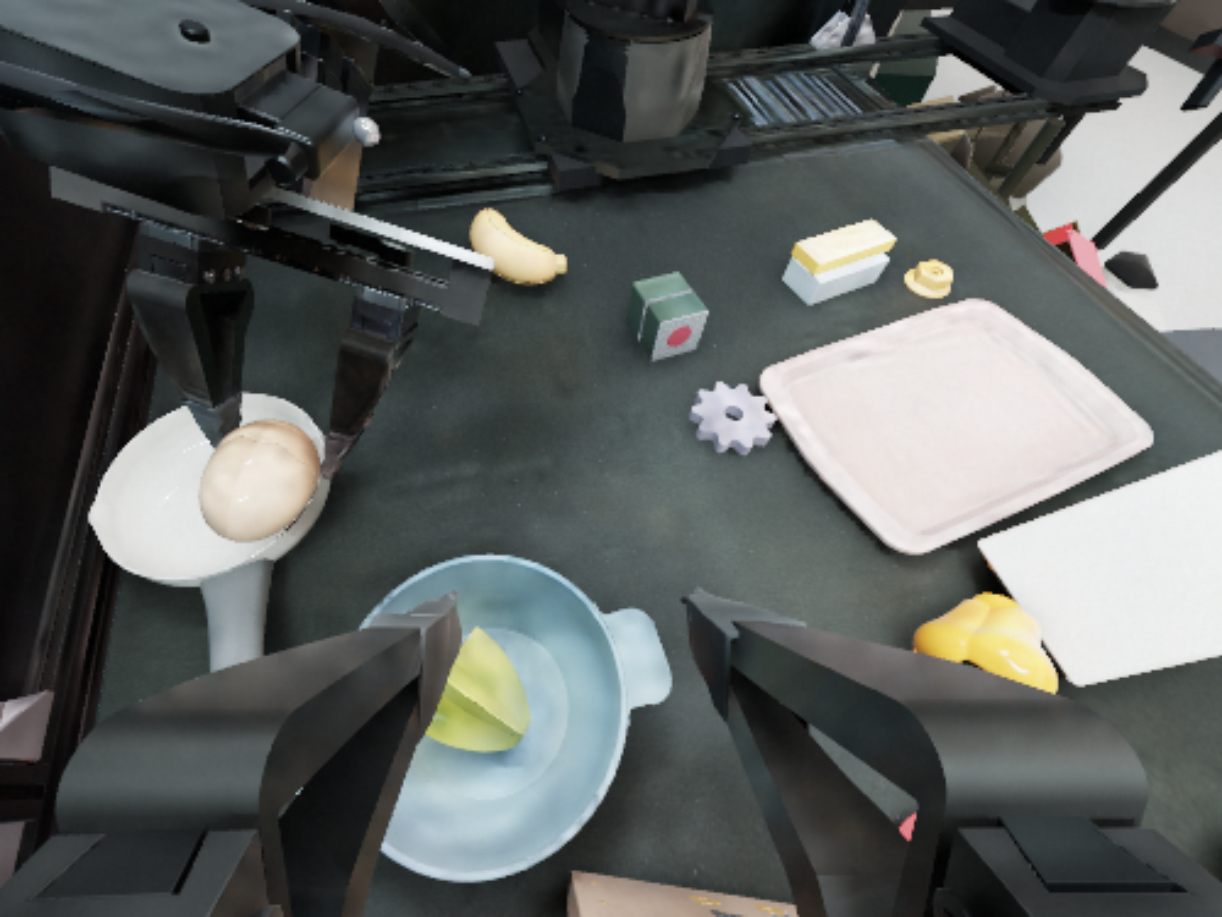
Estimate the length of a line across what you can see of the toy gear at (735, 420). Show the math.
Real size ≈ 5.3 cm
Edges: (696, 396), (767, 440)
Apparent size = sqrt((767 - 696)^2 + (440 - 396)^2) = 84 px
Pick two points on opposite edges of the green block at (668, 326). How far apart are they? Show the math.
Real size ≈ 4.5 cm
Edges: (640, 334), (705, 318)
Apparent size = sqrt((705 - 640)^2 + (334 - 318)^2) = 67 px
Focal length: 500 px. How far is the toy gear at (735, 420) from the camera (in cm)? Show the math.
Depth = focal length * real size / apparent size = 500 * 5.3 / 84 = 31.5 cm
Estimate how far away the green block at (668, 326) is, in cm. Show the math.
Depth = focal length * real size / apparent size = 500 * 4.5 / 67 = 33.6 cm
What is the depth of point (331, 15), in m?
0.140
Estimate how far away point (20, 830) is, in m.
0.201
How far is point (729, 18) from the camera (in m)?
0.608
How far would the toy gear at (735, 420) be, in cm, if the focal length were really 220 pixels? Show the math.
Depth = focal length * real size / apparent size = 220 * 5.3 / 84 = 13.9 cm
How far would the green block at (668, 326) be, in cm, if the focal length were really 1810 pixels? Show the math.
Depth = focal length * real size / apparent size = 1810 * 4.5 / 67 = 121.6 cm
